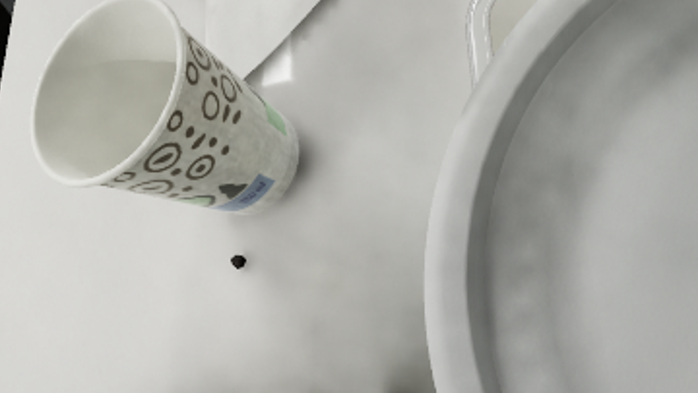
distance from camera to the upright paper cup at <185, 138> - 34.5 cm
physical length of the upright paper cup at <185, 138> - 12.3 cm
